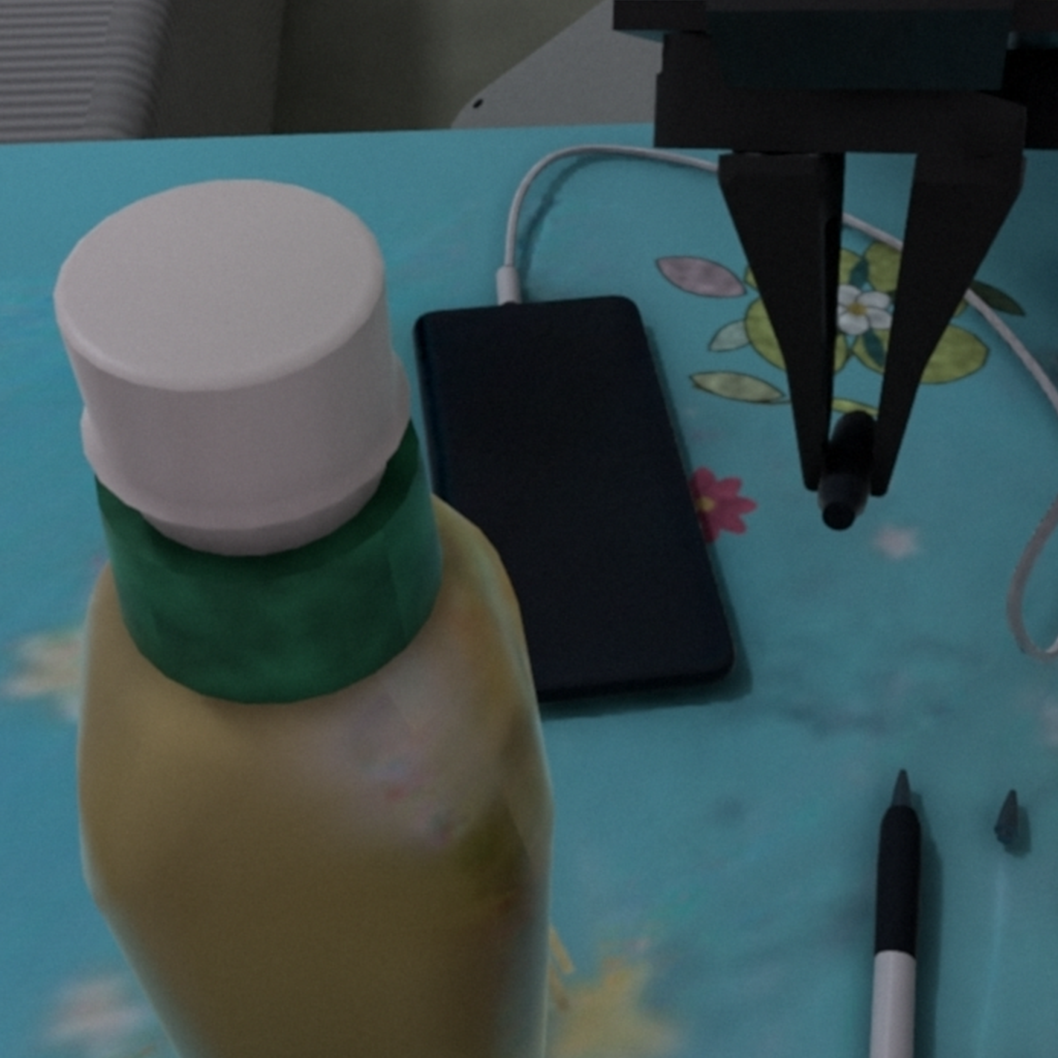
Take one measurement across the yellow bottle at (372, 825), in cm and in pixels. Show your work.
True span ~ 6.6 cm
Endpoints: (84, 877), (553, 793)
Apparent span = sqrt((553 - 84)**2 + (877 - 793)**2) = 476 px
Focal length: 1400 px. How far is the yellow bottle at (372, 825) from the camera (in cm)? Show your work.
Depth = focal length * true span / apparent span = 1400 * 6.6 / 476 = 19.4 cm
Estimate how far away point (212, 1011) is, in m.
0.212
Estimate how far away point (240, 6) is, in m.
1.528
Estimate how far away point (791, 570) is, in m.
0.444
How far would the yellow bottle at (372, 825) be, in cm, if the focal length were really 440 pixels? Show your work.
Depth = focal length * true span / apparent span = 440 * 6.6 / 476 = 6.1 cm
